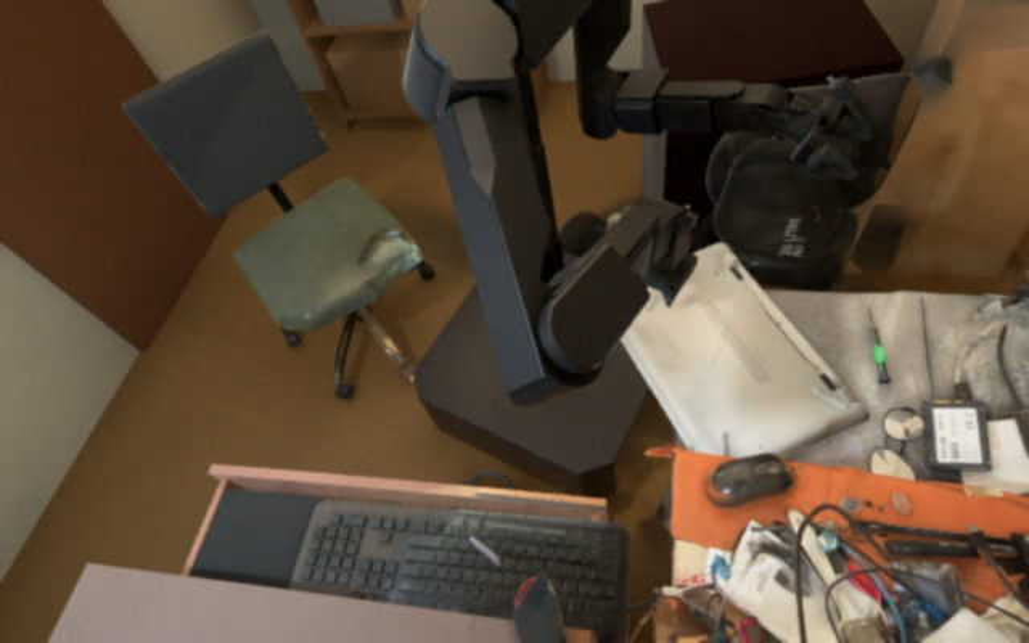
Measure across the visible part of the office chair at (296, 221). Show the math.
True span ≈ 42.7 cm
Opposite edges: (237, 263), (354, 181)
Apparent span = sqrt((354 - 237)^2 + (263 - 181)^2) = 143 px
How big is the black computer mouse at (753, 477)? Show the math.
True span ≈ 10.2 cm
Opposite edges: (704, 492), (787, 468)
Apparent span = sqrt((787 - 704)^2 + (492 - 468)^2) = 86 px
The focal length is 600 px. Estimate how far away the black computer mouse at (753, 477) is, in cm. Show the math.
Depth = focal length * true span / apparent span = 600 * 10.2 / 86 = 71.2 cm
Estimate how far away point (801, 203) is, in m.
1.243
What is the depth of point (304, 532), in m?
0.877
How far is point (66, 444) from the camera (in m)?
1.943
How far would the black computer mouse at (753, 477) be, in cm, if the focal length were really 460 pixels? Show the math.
Depth = focal length * true span / apparent span = 460 * 10.2 / 86 = 54.6 cm
